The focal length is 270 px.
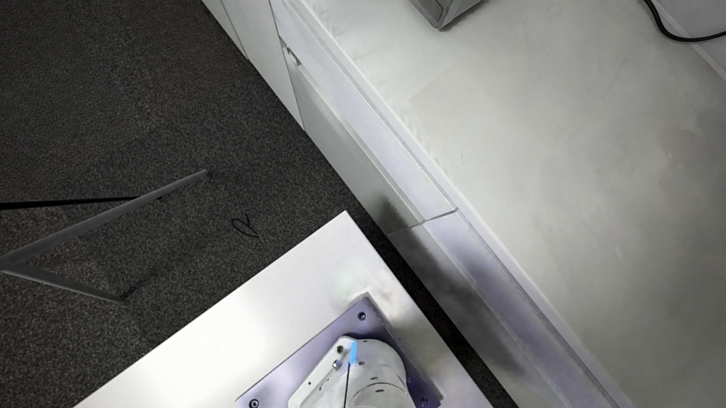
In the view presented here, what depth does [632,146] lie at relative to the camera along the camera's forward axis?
465 mm

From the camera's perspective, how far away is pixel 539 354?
0.558 metres

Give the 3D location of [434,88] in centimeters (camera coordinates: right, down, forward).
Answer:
(12.1, -19.6, 44.9)

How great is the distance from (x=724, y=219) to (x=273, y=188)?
135.0 cm

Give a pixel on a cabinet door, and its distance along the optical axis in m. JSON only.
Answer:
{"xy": [215, 4], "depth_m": 1.065}

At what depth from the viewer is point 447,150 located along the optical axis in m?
0.432

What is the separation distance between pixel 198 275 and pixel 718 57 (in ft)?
5.507

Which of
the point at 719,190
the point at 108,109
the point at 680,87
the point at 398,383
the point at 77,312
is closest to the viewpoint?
the point at 398,383

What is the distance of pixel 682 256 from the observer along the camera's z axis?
43.7cm

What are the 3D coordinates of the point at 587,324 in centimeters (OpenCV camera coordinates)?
(33.9, 18.2, 40.3)

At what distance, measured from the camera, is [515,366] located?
777 mm

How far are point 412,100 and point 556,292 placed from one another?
37.6 centimetres

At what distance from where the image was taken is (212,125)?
1320mm

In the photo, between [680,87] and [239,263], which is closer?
[680,87]

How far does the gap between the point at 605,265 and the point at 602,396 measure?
0.225 meters

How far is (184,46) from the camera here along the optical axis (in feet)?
4.523

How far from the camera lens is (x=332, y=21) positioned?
0.454m

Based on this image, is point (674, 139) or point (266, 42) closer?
point (674, 139)
